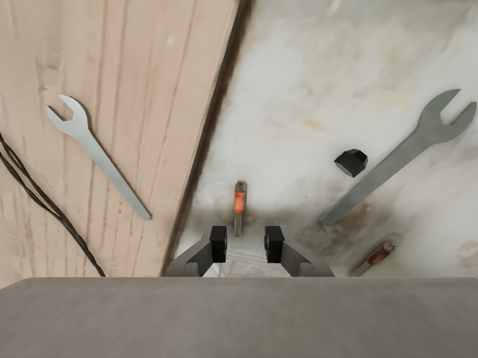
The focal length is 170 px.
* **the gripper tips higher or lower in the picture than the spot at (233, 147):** lower
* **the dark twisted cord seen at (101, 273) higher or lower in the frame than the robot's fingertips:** lower
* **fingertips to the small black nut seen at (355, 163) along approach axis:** 23 mm
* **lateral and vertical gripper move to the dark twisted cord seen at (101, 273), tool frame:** left: 134 mm; down: 60 mm
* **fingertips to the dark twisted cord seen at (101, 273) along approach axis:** 17 mm
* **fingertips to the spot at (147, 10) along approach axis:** 22 mm
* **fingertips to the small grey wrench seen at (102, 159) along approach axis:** 19 mm
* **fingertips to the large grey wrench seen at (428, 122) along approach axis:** 39 mm
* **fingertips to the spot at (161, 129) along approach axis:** 22 mm
